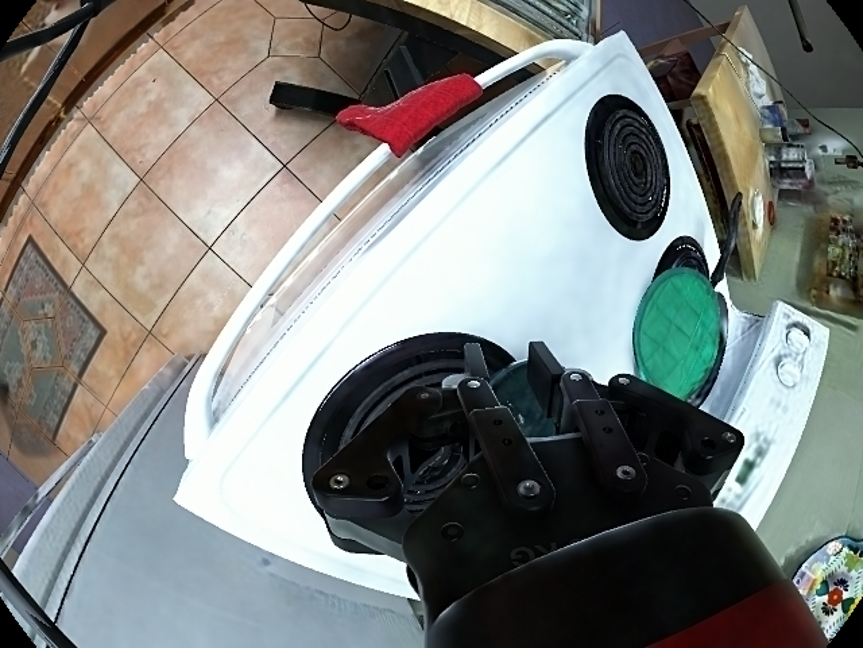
Query: Check whether the green cloth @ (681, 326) lies right of the TCP.
Result: Yes
Query: how much do we shift the wrist sideways to center the fingers on the red kitchen towel @ (402, 116)
Result: 0.065 m left or so.
Query: remaining end effector advance to the red kitchen towel @ (402, 116)?
Result: About 0.203 m along the axis.
Query: The spot at (444, 346) sideways from the fingers: how far?
Result: Probably 0.025 m left.
Query: quick one: wrist camera frame, up or down for the fingers to point at the red kitchen towel @ (402, 116)
Result: Nudge it up.
Query: Along the line the hand is pointing, how far ahead of the fingertips does the spot at (360, 361) lie?
Result: Roughly 0.093 m.
Query: Should the TCP slide left or right to align with the spot at (360, 361)?
Result: The answer is left.
Query: Where does the spot at (441, 350) sit laterally compared with the fingertips?
Result: Something like 0.028 m left.
